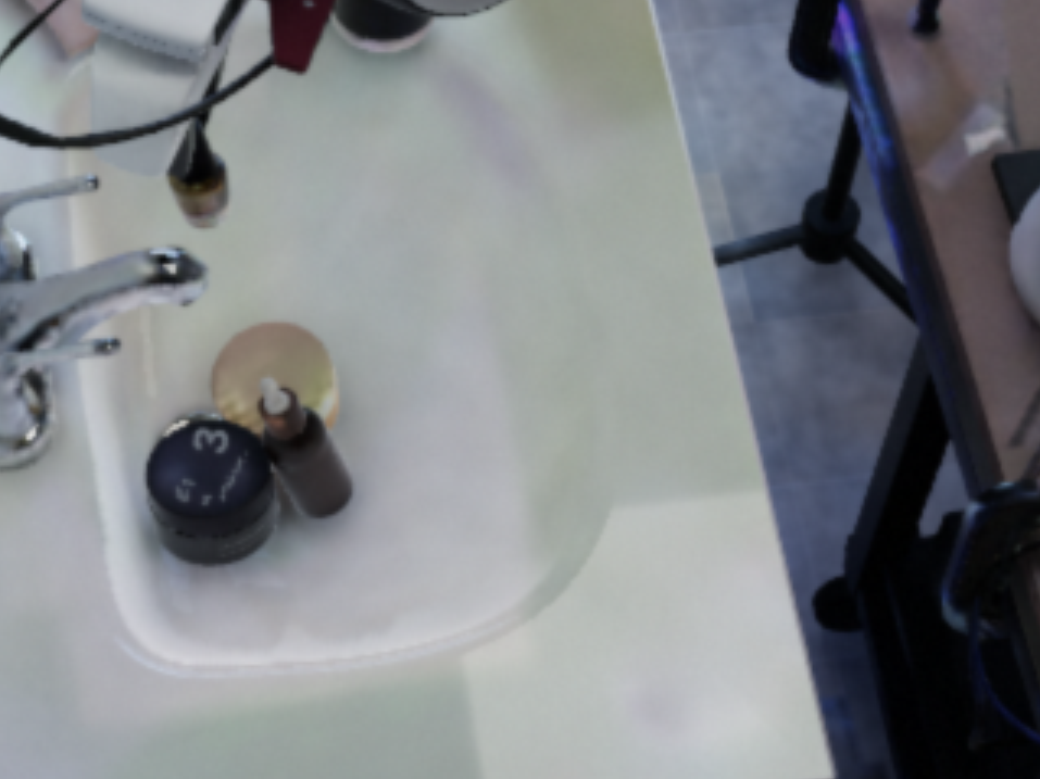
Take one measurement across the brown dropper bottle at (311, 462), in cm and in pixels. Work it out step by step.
Physical span ~ 3.7 cm
Edges: (280, 479), (338, 449)
Span in the image = sqrt((338 - 280)**2 + (479 - 449)**2) = 65 px
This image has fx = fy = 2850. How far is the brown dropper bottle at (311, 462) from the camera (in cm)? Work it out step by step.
Depth = focal length * physical span / span in the image = 2850 * 3.7 / 65 = 162.2 cm
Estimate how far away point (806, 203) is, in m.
2.565
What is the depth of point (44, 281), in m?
1.526
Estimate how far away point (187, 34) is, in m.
1.304
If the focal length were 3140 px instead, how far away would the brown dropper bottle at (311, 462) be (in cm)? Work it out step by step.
Depth = focal length * physical span / span in the image = 3140 * 3.7 / 65 = 178.7 cm
